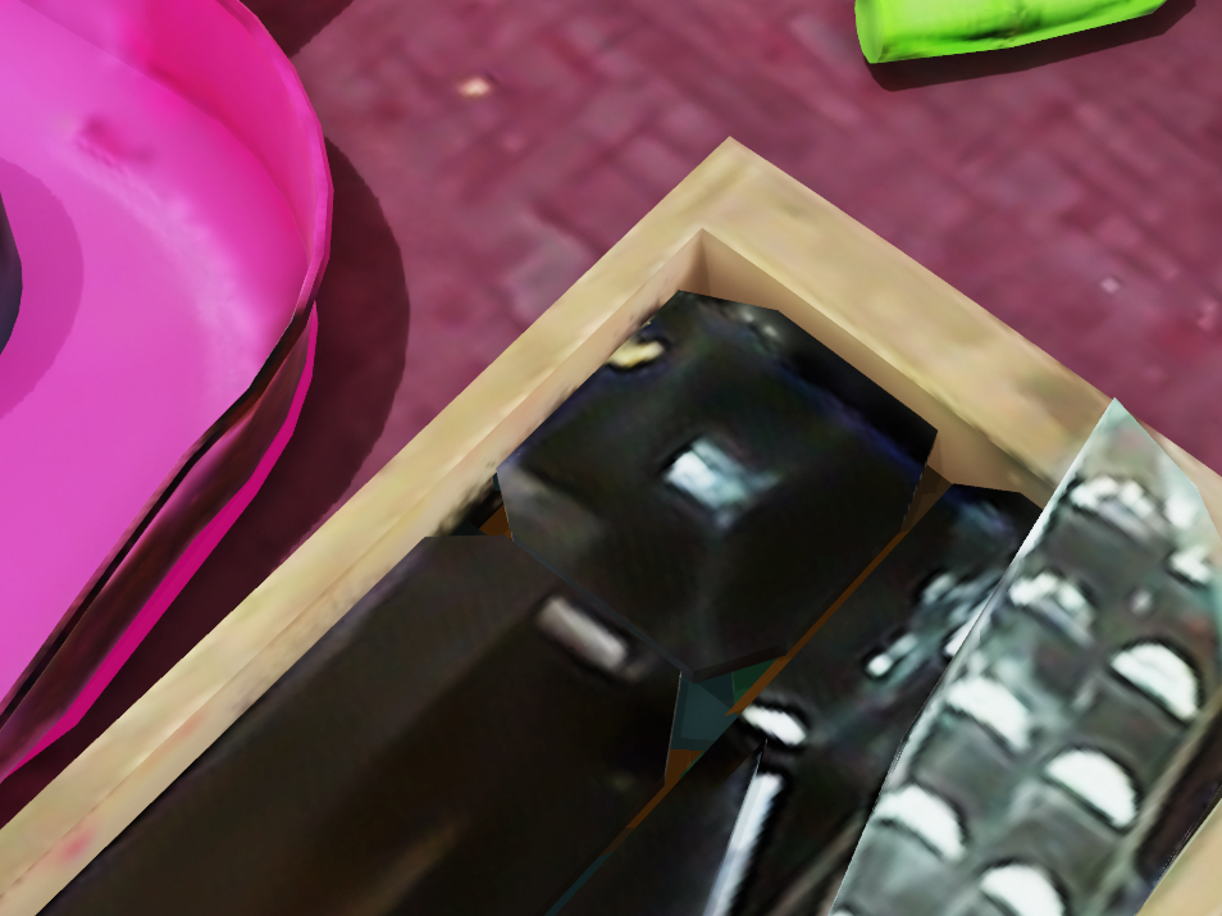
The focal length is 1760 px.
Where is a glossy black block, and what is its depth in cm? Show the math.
Pixel: (669, 482)
Opposite edges: (589, 378), (850, 584)
Size in pixels = √((850 − 589)² + (584 − 378)²) = 333 px
Physical size ≈ 3.8 cm
Distance from the camera = focal length × physical size / size in pixels = 1760 × 3.8 / 333 = 20.1 cm
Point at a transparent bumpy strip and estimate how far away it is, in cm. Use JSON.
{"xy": [1049, 748], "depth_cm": 17.1}
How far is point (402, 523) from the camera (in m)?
0.187
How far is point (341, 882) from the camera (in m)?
0.174
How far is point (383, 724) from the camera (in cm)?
18.1
